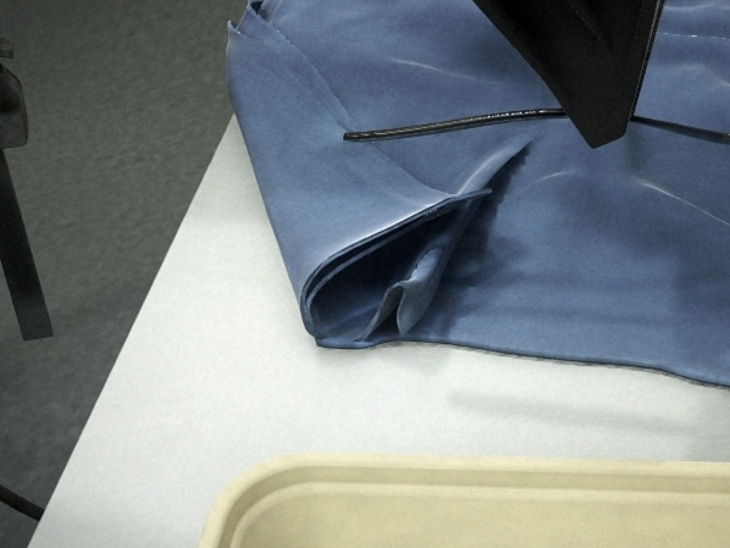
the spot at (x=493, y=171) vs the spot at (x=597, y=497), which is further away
spot at (x=493, y=171)

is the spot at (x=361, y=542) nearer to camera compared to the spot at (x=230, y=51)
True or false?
True.

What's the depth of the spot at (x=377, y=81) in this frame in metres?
0.738

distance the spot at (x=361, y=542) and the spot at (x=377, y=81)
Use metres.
0.305

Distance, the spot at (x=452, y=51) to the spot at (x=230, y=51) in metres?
0.103

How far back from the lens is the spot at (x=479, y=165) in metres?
0.672

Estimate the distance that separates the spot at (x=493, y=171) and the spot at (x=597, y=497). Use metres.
0.213

